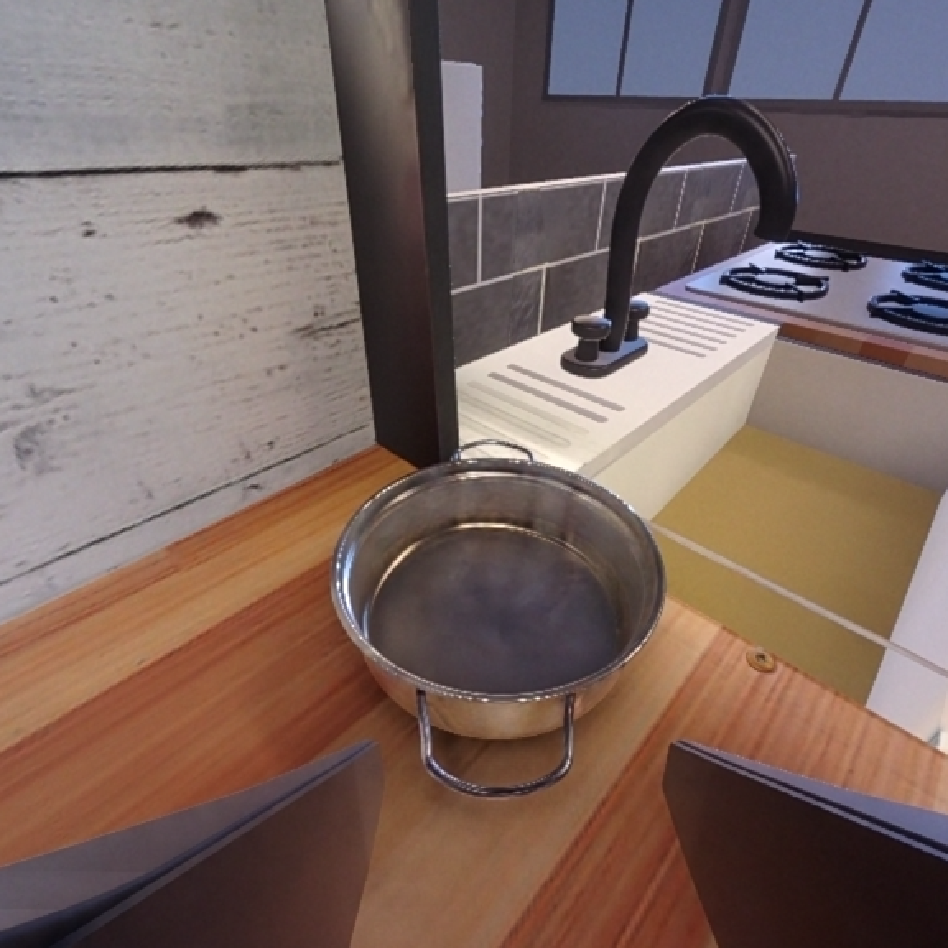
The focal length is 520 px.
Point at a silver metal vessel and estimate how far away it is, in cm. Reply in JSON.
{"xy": [458, 563], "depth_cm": 18.7}
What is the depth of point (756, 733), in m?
0.141
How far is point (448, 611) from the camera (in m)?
0.170
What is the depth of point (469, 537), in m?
0.199
